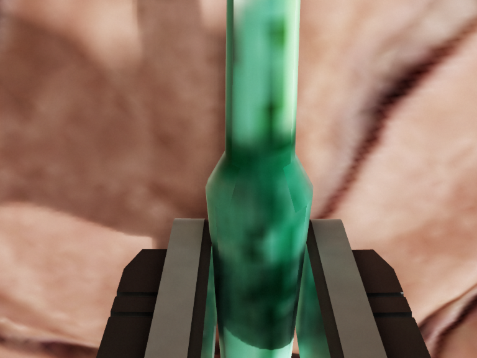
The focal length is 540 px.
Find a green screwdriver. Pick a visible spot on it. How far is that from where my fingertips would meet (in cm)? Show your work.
Where the fingertips would meet: at (257, 288), depth: about 9.0 cm
Green screwdriver: at (259, 89), depth: about 6.6 cm
Forward = object depth - fingertip depth = 6.6 - 9.0 = -2.4 cm
Right of the fingertips: about -0.1 cm
Down from the fingertips: about -2.9 cm
Total distance = sqrt(forward^2 + right^2 + down^2) = sqrt((-2.4)^2 + (-0.1)^2 + (-2.9)^2) = 3.8 cm
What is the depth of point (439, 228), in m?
0.110
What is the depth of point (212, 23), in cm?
9.0
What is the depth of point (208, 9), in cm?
8.9
